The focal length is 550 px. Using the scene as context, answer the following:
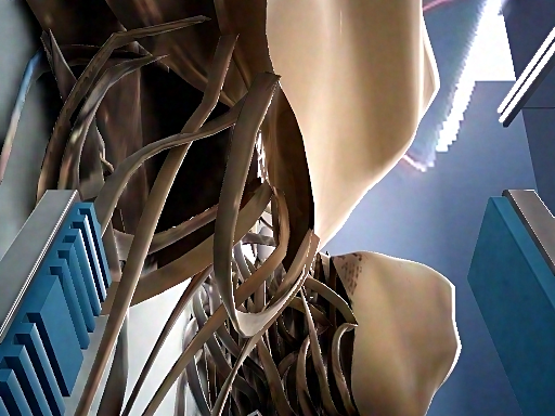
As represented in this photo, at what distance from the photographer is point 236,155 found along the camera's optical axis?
0.26 meters

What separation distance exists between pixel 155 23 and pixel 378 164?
0.784ft

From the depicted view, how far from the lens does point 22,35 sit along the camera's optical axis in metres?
0.25

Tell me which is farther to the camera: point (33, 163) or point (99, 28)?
point (99, 28)

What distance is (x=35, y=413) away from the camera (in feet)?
0.26

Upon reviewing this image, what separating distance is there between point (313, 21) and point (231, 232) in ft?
0.44

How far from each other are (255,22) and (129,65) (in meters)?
0.10

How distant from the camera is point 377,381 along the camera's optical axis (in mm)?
817

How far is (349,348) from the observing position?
41.90 inches

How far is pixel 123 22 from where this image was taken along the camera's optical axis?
0.841ft

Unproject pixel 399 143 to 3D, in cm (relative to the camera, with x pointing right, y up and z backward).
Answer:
(10.3, 5.4, -46.2)

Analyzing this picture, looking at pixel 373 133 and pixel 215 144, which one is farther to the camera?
pixel 215 144

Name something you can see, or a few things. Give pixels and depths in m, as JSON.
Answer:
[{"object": "tan bag", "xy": [347, 89], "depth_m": 0.393}]

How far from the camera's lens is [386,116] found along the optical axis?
440 millimetres

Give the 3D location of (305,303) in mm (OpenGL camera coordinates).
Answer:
(39, -137, -782)

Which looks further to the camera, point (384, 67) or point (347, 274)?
point (347, 274)

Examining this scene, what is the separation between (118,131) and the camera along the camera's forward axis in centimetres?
35.8

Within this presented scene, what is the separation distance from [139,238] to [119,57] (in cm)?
10.1
